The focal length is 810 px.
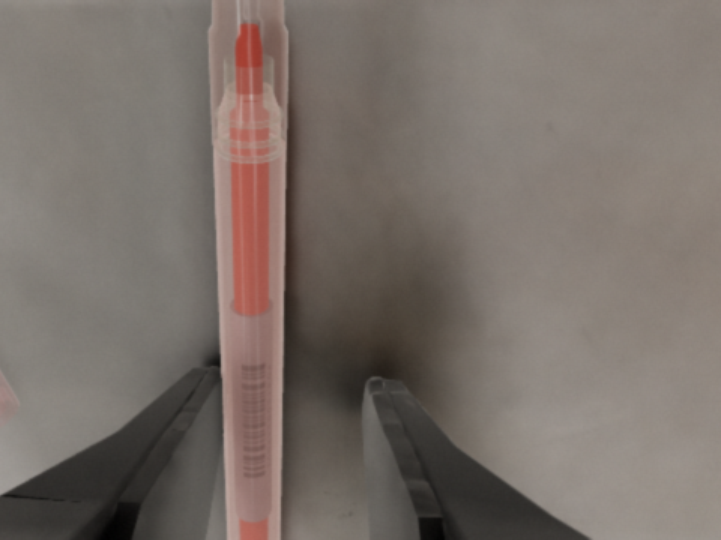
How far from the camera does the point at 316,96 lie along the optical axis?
12.2 centimetres

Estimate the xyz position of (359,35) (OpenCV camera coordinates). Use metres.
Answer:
(0.000, -0.034, 0.118)

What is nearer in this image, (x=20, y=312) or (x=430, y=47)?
(x=430, y=47)

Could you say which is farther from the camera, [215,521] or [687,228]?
[215,521]

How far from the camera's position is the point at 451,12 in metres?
0.117

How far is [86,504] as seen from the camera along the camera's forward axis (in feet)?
0.275

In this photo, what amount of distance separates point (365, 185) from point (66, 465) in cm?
6.2

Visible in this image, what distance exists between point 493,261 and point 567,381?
0.102 ft

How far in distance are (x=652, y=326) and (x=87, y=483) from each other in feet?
0.333

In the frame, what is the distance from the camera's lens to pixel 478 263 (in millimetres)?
139

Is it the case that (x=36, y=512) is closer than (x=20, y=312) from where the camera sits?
Yes

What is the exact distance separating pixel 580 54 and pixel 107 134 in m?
0.072

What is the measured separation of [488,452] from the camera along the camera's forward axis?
6.38 inches

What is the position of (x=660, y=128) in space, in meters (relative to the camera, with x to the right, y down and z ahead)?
(0.046, -0.022, 0.127)

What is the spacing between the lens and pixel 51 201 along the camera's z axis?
5.11 inches

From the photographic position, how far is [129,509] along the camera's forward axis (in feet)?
0.283

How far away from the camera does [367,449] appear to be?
0.142 meters
